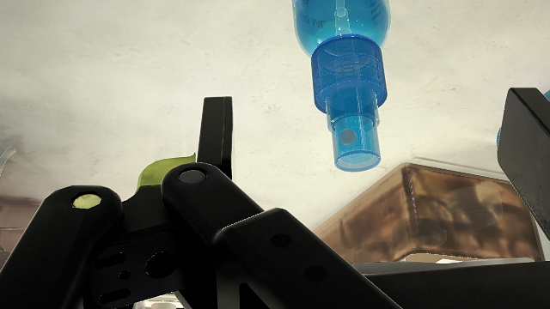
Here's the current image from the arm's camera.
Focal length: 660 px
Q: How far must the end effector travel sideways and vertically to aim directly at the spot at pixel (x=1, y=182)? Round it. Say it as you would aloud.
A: Left by twenty-one centimetres, down by eighteen centimetres.
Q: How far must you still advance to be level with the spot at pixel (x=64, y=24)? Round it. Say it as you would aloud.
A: Sixteen centimetres.
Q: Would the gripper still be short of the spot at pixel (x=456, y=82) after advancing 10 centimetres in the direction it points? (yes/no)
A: Yes.
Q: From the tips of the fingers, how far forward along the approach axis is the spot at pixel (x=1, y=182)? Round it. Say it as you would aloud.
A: Twenty-seven centimetres.
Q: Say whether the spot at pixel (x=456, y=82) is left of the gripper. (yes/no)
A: No.
